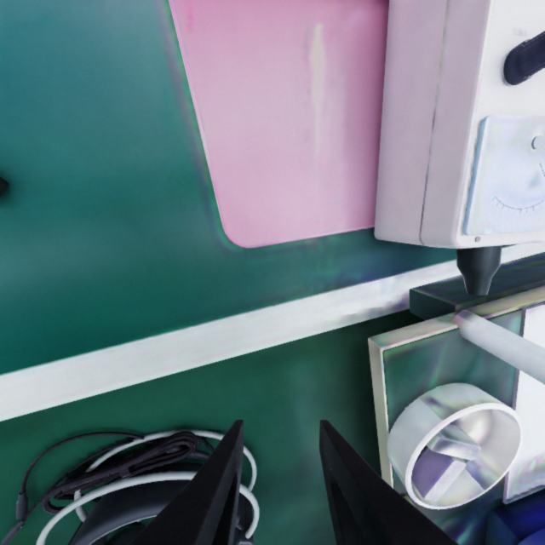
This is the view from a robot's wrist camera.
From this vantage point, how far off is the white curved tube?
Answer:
Approximately 112mm
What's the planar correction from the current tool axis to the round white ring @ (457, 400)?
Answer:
Right: 120mm and down: 22mm
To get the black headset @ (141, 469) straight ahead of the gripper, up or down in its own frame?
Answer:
Down
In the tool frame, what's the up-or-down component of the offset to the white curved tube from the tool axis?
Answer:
Up: 20mm
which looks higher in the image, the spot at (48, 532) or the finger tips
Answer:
The finger tips
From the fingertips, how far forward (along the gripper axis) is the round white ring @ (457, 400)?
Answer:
Approximately 44mm
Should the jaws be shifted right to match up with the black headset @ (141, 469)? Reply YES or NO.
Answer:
NO
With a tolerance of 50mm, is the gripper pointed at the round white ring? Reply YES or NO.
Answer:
NO
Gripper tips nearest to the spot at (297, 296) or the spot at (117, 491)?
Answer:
The spot at (297, 296)
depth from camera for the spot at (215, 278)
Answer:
Approximately 162mm
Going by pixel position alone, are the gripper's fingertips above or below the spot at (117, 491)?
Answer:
Above
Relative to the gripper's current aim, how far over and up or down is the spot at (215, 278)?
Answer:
Left: 52mm and up: 54mm
